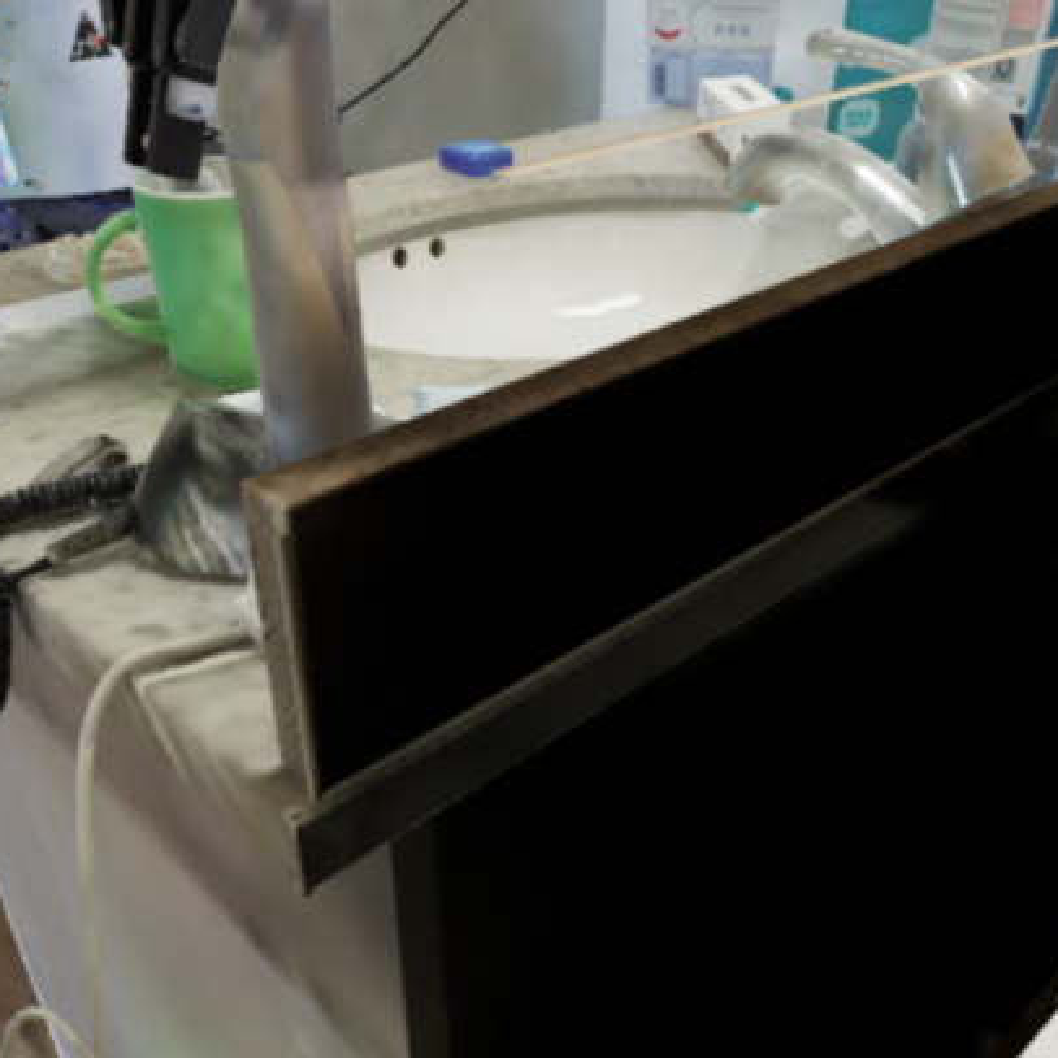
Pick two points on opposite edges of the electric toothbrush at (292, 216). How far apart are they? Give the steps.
Real size ≈ 2.9 cm
Edge pixels: (239, 222), (350, 210)
Apparent size = √((350 - 239)² + (222 - 210)²) = 112 px
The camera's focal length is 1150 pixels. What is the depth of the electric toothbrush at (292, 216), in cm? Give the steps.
Depth = focal length × real size / apparent size = 1150 × 2.9 / 112 = 29.8 cm
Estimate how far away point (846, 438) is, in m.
0.405
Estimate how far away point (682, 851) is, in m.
0.461
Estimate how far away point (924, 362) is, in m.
0.421
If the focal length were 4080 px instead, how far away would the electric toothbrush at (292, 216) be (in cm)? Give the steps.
Depth = focal length × real size / apparent size = 4080 × 2.9 / 112 = 105.6 cm
